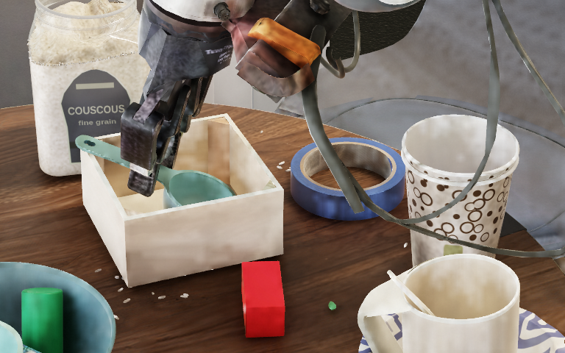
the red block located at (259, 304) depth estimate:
1133 millimetres
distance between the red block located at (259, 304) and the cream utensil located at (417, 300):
167 millimetres
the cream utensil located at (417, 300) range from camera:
1004 millimetres
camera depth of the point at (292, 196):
1312 millimetres
